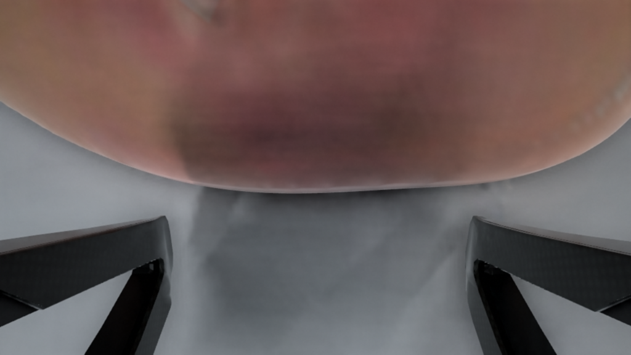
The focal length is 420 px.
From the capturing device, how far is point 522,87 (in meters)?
0.08

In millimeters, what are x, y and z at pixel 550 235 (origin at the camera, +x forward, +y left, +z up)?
(73, -41, -10)

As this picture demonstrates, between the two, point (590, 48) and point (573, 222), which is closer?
point (590, 48)

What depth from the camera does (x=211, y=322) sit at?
0.12m

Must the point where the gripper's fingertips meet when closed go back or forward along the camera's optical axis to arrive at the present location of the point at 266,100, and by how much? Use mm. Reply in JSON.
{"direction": "back", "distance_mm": 21}

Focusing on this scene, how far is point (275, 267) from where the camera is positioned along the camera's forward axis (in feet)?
0.38

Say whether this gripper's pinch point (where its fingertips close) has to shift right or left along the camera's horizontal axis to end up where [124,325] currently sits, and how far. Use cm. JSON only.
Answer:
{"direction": "left", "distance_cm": 4.0}

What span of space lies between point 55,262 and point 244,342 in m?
0.07

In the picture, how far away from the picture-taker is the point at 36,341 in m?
0.12

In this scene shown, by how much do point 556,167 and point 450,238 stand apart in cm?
3.6

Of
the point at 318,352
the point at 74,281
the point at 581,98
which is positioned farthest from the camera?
the point at 318,352

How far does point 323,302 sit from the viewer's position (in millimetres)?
115

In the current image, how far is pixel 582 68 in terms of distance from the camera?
84 millimetres

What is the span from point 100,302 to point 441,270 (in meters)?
0.10

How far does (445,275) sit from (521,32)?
6.5cm

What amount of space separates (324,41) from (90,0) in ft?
0.15

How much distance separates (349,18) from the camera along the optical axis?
0.07 metres

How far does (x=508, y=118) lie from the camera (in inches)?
3.45

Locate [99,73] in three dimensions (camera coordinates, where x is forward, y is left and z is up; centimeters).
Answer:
(8.5, 4.4, 2.1)

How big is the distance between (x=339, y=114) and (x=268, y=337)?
6.6 cm

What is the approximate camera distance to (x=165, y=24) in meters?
0.08

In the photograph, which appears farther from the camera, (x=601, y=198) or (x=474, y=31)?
(x=601, y=198)

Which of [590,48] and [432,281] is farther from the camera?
[432,281]

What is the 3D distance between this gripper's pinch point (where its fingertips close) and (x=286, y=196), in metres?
0.02

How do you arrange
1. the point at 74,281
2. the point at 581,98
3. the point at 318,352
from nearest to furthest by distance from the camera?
the point at 74,281
the point at 581,98
the point at 318,352

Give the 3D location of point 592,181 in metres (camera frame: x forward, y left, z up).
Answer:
(0.116, -0.078, -0.001)

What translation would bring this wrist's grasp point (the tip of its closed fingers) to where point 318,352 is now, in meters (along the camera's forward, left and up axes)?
(0.008, -0.001, -0.032)
